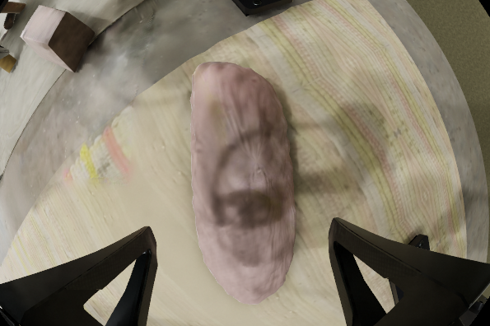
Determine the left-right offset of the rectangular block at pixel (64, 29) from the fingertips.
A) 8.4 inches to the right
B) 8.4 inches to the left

B

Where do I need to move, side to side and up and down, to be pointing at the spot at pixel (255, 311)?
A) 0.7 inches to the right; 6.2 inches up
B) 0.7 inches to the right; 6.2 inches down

B

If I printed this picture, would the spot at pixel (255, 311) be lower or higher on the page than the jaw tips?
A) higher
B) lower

B

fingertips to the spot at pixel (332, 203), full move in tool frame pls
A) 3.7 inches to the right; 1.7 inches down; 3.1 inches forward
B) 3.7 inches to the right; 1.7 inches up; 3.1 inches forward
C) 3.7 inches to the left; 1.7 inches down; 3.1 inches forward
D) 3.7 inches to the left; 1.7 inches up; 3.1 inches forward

A

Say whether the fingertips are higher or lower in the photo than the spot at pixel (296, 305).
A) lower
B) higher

B

